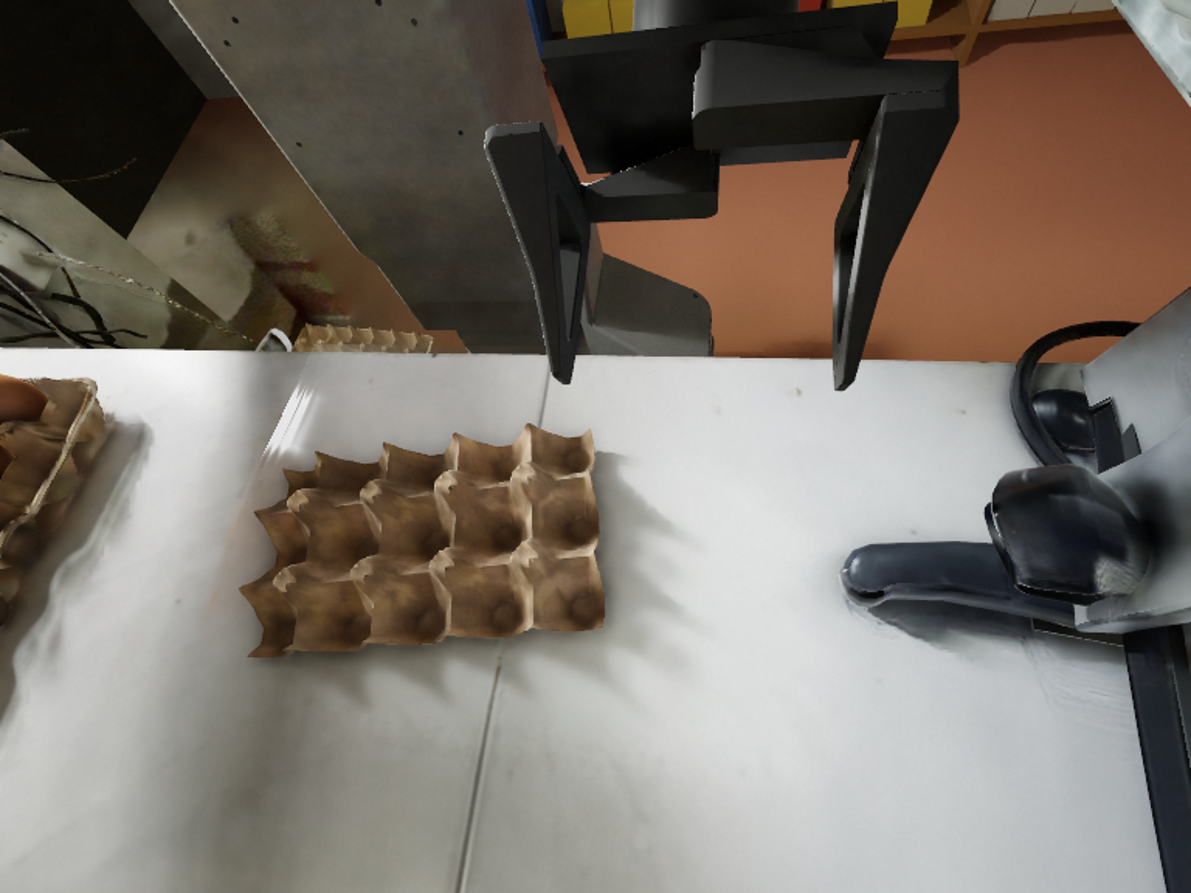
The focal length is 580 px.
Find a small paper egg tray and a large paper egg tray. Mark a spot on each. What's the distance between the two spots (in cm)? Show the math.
Small paper egg tray: at (380, 524), depth ≈ 34.9 cm
Large paper egg tray: at (81, 411), depth ≈ 42.4 cm
Difference in the image plane ≈ 25.9 cm
Depth difference = 42.4 - 34.9 = 7.5 cm
Distance = sqrt(difference in the image plane^2 + depth difference^2) = sqrt(25.9^2 + 7.5^2) = 27.0 cm
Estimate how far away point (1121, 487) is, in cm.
23.4
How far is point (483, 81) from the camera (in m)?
0.40
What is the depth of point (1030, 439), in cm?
32.5
